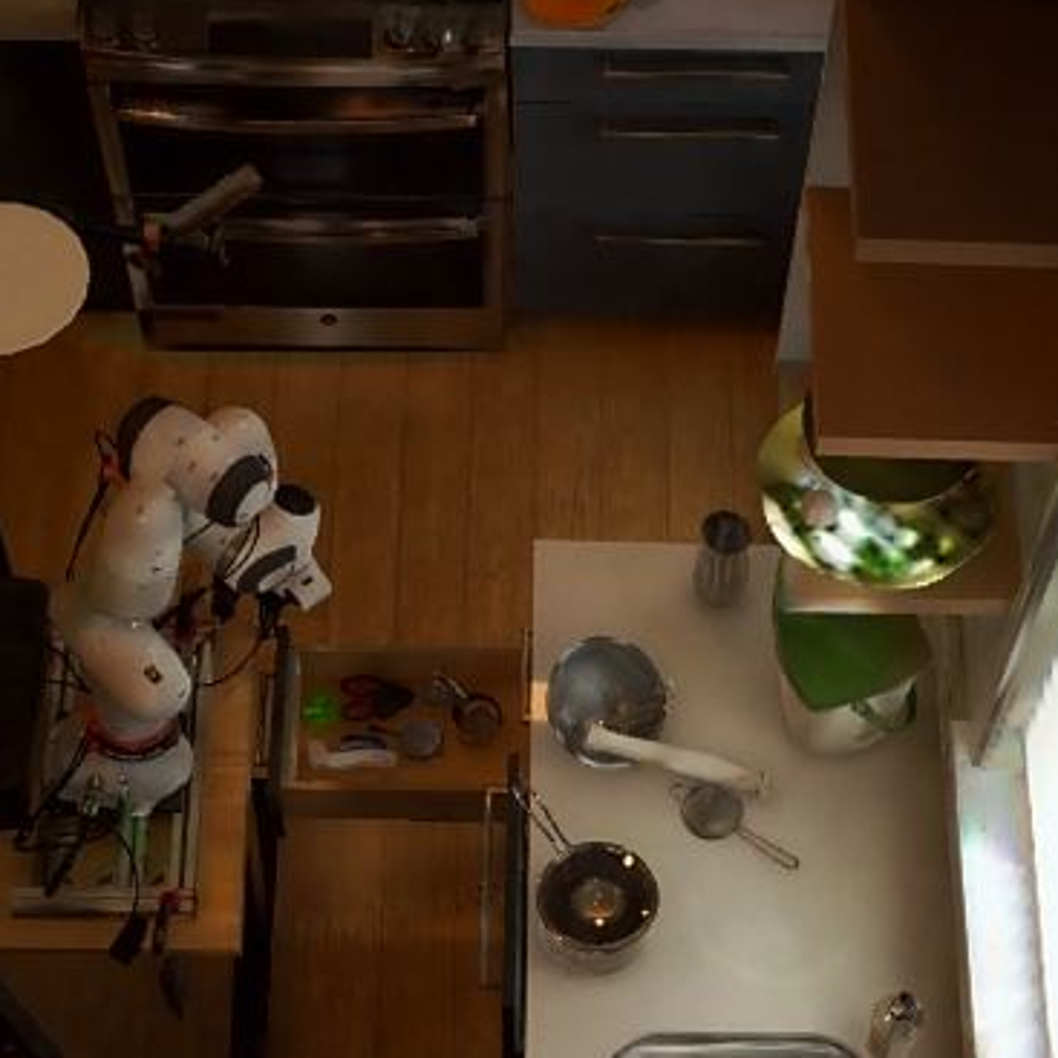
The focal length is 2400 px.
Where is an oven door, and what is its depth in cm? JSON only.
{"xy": [405, 283], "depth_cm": 480.6}
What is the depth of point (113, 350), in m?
5.016
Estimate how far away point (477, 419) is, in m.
5.000
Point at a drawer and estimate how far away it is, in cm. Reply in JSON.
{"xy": [606, 165], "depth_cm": 462.8}
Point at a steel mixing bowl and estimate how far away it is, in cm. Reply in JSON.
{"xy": [589, 664], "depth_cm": 362.2}
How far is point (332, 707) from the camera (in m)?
3.958
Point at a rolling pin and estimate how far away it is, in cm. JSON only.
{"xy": [701, 762], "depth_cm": 355.9}
